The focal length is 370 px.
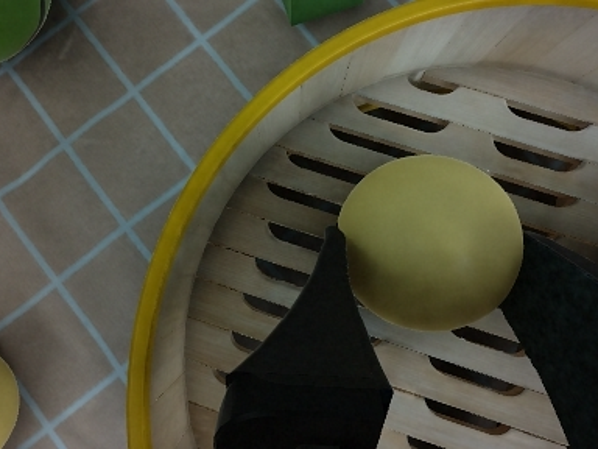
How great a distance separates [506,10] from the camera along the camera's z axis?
10.9 cm

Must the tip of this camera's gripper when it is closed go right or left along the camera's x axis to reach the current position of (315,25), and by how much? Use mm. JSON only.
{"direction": "left", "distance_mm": 32}

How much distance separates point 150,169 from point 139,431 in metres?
0.11

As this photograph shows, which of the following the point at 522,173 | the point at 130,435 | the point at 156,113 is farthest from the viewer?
the point at 156,113

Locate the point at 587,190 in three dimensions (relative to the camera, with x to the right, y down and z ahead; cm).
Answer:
(10.3, -1.2, 13.8)

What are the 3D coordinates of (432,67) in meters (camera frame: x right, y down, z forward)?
(0.049, -0.058, 0.140)

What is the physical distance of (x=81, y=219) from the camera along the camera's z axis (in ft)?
0.52

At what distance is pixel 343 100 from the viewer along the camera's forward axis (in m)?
0.14

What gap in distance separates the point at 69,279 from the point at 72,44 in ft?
0.36

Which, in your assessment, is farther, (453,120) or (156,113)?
(156,113)

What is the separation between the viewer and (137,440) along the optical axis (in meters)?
0.09

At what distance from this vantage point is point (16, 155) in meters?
0.16

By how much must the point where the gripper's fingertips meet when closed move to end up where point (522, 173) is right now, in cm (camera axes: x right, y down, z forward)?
(4.2, -2.5, 1.6)

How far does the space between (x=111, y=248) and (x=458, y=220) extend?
0.450 feet

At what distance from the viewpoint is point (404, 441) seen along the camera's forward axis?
0.424ft

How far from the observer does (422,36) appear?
11.6 centimetres

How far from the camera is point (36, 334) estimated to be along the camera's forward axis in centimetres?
15.5

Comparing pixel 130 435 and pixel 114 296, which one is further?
pixel 114 296

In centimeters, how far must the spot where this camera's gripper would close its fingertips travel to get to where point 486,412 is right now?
6.3

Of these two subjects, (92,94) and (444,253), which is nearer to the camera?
(444,253)

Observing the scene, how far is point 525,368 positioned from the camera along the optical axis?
0.433 feet

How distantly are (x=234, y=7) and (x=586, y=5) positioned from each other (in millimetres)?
133

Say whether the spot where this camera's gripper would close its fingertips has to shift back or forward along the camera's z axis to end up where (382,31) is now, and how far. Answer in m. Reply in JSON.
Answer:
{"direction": "back", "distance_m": 0.021}

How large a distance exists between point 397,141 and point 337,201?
32 mm

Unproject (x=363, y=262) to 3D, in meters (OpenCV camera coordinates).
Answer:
(0.018, 0.011, 0.104)

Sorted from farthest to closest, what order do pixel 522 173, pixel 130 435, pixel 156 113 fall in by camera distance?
1. pixel 156 113
2. pixel 522 173
3. pixel 130 435

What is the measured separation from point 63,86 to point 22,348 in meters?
0.12
